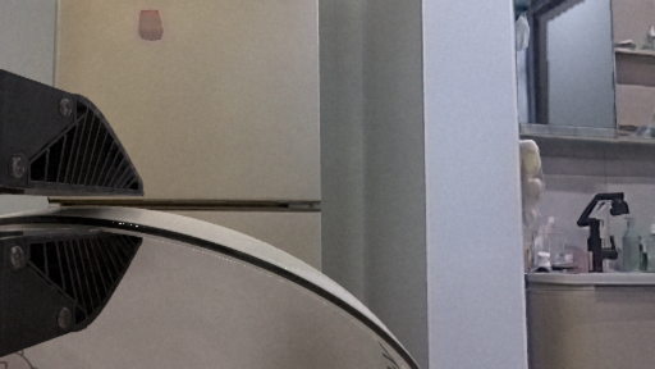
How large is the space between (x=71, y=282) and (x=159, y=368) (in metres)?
0.133

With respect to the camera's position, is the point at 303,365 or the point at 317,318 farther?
the point at 303,365

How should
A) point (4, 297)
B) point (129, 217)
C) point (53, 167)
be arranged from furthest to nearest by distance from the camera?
point (129, 217) → point (53, 167) → point (4, 297)

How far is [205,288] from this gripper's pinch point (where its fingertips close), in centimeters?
4.9

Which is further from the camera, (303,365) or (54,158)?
(303,365)

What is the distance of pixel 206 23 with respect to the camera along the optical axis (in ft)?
4.217

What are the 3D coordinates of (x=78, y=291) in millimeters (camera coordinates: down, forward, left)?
(27, 156, 62)

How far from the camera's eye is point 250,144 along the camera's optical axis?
4.193 ft

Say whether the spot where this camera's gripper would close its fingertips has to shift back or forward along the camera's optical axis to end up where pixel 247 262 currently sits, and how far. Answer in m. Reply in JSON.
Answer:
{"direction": "back", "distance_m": 0.026}

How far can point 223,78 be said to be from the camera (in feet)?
4.199

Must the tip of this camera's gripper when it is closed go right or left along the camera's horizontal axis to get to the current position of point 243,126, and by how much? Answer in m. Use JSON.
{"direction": "left", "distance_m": 0.102}

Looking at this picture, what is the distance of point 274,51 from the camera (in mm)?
1316

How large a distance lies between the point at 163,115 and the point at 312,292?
3.699 ft

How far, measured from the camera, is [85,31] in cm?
123.5

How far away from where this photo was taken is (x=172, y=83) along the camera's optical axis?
1.254 m

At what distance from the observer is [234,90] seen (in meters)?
1.283

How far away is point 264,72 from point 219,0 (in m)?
0.174

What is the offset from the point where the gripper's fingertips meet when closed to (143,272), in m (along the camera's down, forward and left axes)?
(0.023, 0.029, -0.004)

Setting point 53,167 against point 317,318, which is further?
point 317,318

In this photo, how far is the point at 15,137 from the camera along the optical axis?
0.433ft

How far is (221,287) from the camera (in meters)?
0.225

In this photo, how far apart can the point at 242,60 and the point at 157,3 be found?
0.666 ft

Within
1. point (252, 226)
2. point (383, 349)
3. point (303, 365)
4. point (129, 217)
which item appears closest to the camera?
point (129, 217)

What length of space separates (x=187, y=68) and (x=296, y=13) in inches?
10.41

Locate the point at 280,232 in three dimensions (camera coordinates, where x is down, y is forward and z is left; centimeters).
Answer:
(9.8, 127.4, 9.5)

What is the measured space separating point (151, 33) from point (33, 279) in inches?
47.25

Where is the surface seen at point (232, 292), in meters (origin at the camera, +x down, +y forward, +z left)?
(0.039, 0.226, 0.034)
